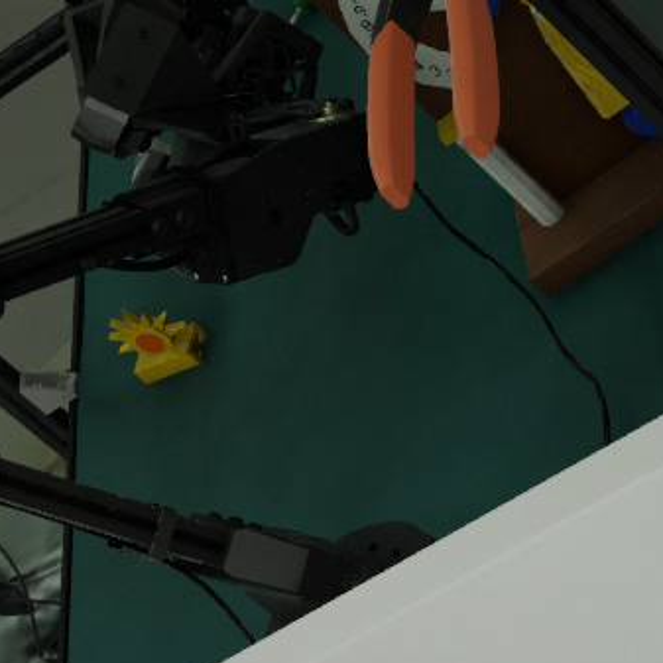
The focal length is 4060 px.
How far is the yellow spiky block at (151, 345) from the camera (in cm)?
272.1
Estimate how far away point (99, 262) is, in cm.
208.5
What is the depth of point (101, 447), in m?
2.713
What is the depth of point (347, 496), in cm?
248.3
